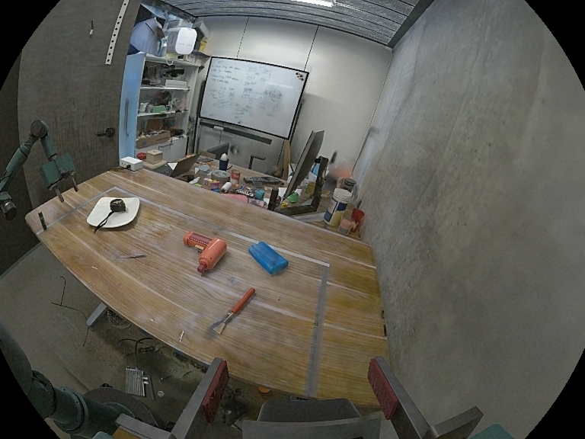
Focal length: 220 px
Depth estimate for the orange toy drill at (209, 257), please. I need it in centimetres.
60.1cm from the camera.

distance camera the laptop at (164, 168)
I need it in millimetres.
The depth is 1335mm.

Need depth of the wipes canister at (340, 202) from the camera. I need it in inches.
Somewhere near 48.6in.

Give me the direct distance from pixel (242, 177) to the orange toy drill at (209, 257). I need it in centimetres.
Somewhere around 105.4cm.

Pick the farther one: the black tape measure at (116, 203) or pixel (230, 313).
The black tape measure at (116, 203) is deeper.

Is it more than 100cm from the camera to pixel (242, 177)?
yes

